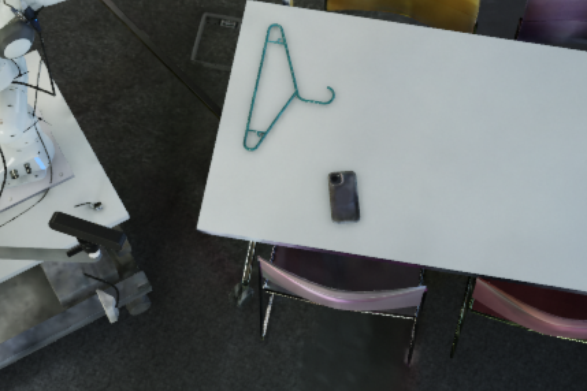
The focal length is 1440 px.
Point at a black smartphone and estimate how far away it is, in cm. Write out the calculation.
Position in the image: (344, 186)
Endpoints: (330, 198), (358, 196)
Apparent size = sqrt((358 - 330)**2 + (198 - 196)**2) = 28 px
True size ~ 7.9 cm
Distance from the camera = focal length * true size / apparent size = 1440 * 7.9 / 28 = 406.3 cm
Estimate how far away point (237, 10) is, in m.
5.129
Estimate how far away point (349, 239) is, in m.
3.982
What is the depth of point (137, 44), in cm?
506.6
